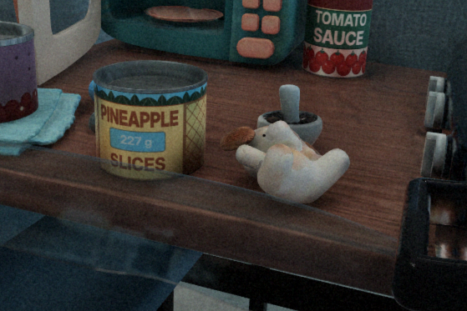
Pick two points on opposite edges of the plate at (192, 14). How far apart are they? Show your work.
True size ≈ 8.6 cm
Edge pixels: (143, 11), (222, 16)
Size in the image = √((222 − 143)² + (16 − 11)²) = 79 px
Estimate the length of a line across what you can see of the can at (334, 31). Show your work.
True size ≈ 6.4 cm
Edge pixels: (305, 29), (369, 35)
Size in the image = √((369 − 305)² + (35 − 29)²) = 64 px
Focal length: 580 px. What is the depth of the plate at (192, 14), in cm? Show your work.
Distance from the camera = focal length × true size / size in the image = 580 × 8.6 / 79 = 63.1 cm
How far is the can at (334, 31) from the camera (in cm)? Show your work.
Distance from the camera = focal length × true size / size in the image = 580 × 6.4 / 64 = 58.0 cm
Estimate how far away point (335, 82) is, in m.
0.566
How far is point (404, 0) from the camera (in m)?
0.640
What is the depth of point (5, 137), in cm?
36.0
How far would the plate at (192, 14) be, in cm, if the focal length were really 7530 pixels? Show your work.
Distance from the camera = focal length × true size / size in the image = 7530 × 8.6 / 79 = 819.7 cm
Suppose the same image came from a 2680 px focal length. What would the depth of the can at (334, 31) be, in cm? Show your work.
Distance from the camera = focal length × true size / size in the image = 2680 × 6.4 / 64 = 268.0 cm
